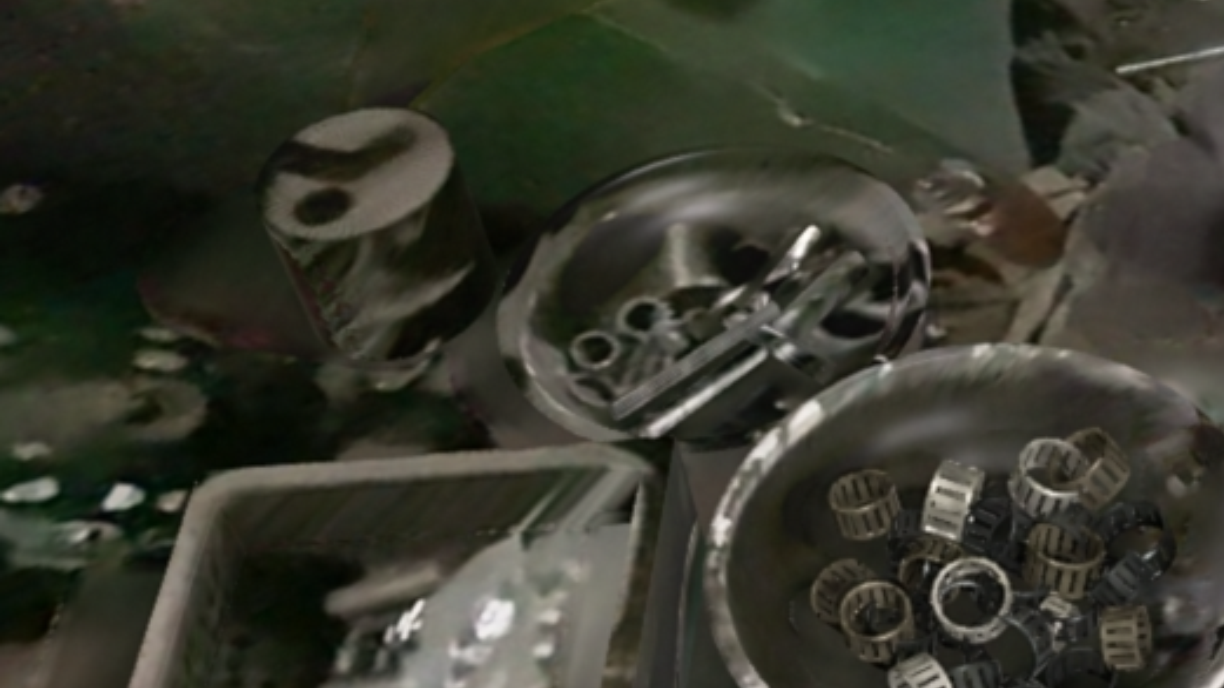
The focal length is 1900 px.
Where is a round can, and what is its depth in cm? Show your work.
Location: (381, 174)
Endpoints: (327, 115), (435, 347)
Size in pixels = sqrt((435 - 327)**2 + (347 - 115)**2) = 256 px
True size ~ 13.3 cm
Distance = focal length * true size / size in pixels = 1900 * 13.3 / 256 = 98.7 cm
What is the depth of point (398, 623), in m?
0.824
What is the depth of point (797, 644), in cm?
82.9
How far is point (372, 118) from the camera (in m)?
0.984
